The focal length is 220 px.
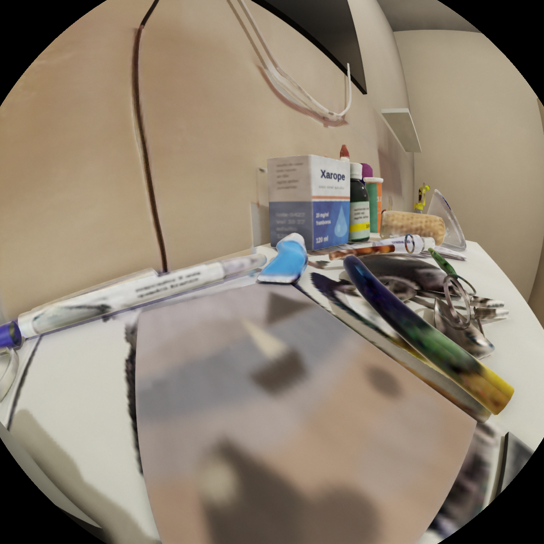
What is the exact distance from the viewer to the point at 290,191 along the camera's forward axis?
0.19 meters

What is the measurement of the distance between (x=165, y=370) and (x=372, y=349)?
7.0 centimetres

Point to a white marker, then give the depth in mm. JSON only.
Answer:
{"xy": [118, 297], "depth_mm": 93}

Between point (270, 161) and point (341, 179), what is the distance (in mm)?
74

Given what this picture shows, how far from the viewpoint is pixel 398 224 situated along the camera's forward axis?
0.728ft

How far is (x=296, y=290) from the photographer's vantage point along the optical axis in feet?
0.39

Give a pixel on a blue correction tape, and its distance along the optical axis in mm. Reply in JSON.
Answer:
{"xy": [288, 249], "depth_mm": 144}

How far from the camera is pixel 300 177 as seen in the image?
0.603 feet

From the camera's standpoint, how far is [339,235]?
22.3 centimetres

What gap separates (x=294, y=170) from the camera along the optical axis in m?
0.18

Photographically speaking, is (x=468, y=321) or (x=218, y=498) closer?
(x=218, y=498)

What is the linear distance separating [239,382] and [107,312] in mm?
85

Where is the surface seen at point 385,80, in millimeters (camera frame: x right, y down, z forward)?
(494, -832, 602)

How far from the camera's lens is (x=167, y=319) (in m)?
0.09

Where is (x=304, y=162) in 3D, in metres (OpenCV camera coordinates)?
(0.029, -0.097, 0.177)

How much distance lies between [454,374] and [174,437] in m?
0.08

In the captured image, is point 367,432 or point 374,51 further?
point 374,51

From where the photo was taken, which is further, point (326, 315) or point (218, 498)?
point (326, 315)

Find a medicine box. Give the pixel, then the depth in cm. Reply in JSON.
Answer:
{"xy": [303, 209], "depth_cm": 19.3}

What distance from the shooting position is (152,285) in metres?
0.10
